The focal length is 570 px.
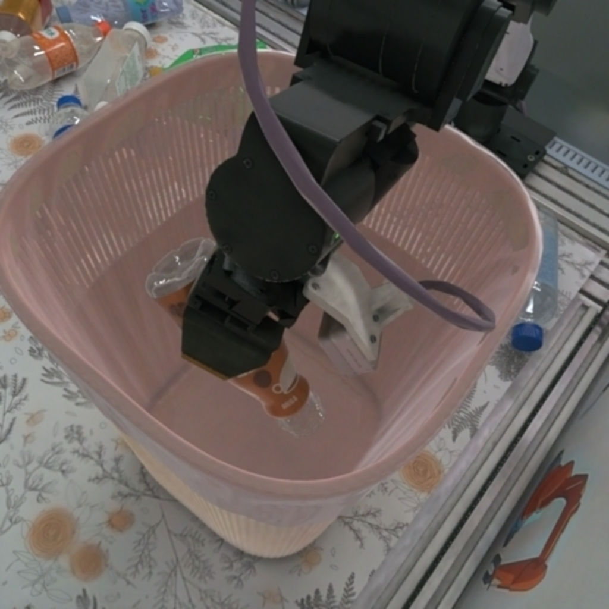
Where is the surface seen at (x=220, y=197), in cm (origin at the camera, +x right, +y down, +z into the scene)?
(-3.5, -4.4, 23.7)

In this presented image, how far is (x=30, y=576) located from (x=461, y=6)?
0.501 meters

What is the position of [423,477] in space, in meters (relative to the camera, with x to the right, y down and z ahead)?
(0.111, 0.162, 0.534)

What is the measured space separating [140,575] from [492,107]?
65.9 centimetres

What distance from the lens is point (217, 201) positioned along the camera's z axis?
9.40 inches

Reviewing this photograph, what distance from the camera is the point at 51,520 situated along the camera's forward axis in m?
0.485

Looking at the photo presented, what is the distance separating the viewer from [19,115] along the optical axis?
2.451 feet

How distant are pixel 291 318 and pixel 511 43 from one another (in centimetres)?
39.1

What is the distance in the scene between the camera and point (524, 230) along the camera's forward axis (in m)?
0.312

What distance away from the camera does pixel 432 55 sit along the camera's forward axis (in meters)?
0.241

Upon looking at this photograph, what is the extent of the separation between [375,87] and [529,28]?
1.389 feet

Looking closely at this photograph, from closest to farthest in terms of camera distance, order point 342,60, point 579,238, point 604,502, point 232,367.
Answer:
point 342,60 → point 232,367 → point 604,502 → point 579,238

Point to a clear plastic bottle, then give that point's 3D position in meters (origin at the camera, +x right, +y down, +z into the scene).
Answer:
(32, 58), at (-0.350, -0.317, 0.734)

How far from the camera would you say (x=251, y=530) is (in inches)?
13.91

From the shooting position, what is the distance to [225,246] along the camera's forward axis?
0.249 m

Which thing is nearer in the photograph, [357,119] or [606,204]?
[357,119]

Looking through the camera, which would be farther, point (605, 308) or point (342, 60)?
point (605, 308)

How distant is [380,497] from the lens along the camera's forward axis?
1.706ft
